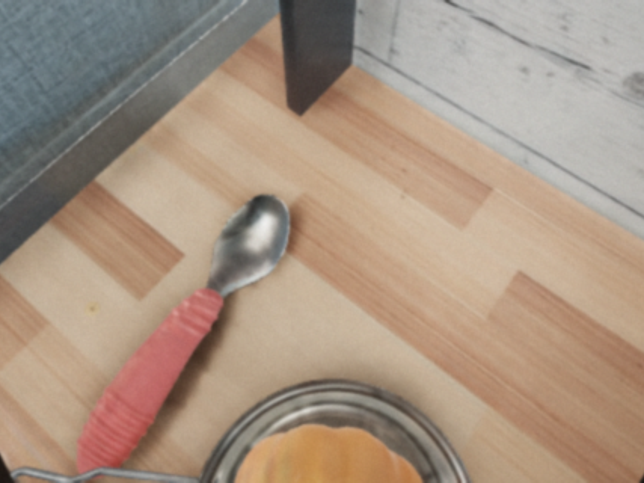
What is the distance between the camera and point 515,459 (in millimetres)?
192

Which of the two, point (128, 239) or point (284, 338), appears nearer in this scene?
point (284, 338)

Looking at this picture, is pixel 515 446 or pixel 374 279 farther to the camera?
pixel 374 279

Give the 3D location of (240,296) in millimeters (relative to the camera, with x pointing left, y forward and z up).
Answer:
(37, 220, -25)

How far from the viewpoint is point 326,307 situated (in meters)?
0.22

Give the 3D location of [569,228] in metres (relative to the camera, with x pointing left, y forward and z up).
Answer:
(-0.119, 0.232, 0.006)

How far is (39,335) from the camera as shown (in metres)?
0.21

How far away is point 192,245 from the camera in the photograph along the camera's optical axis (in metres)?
0.23

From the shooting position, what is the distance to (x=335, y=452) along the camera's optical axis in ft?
0.42

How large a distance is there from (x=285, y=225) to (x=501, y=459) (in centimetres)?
13.4

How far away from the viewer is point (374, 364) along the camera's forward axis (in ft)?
0.68

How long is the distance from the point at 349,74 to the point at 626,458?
0.734 feet

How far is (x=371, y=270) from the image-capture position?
0.23m

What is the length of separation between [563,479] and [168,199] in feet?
0.70

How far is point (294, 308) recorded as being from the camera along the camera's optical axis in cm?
21.8

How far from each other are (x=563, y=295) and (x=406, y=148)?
103 mm

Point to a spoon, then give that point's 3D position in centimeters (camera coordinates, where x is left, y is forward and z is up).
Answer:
(122,400), at (7.7, 18.6, -6.1)
